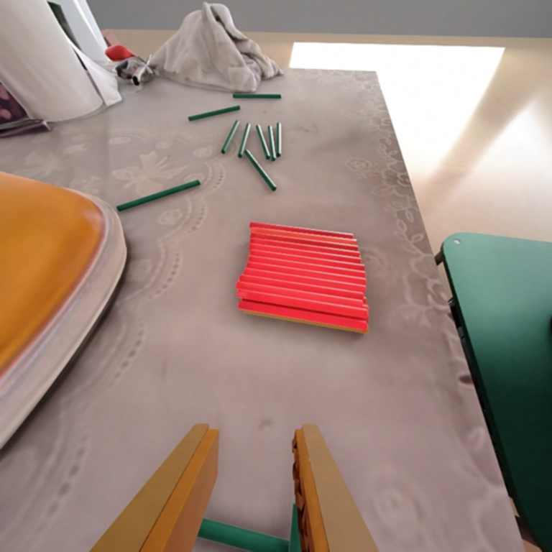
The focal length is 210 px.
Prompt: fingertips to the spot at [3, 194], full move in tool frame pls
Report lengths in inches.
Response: You'd move 5.9 in to the left, 4.1 in up and 1.8 in forward.

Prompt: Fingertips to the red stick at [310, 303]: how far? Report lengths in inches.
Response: 2.9 in in a straight line.

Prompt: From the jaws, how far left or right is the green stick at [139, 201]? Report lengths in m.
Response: About 0.115 m to the left, I think.

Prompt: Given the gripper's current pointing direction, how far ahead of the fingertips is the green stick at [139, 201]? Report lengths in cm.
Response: It's 10.9 cm.

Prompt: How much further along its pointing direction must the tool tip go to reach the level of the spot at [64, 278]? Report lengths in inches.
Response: 1.7 in in the pointing direction.

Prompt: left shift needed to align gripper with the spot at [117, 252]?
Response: yep

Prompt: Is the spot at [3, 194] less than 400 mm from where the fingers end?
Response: yep

